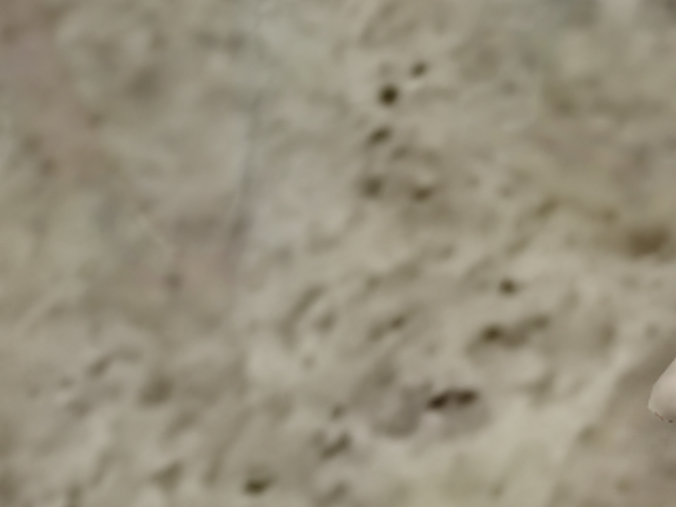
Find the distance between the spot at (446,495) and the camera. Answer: 431 millimetres
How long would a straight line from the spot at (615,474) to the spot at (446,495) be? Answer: 16 millimetres
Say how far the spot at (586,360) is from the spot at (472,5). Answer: 43 millimetres
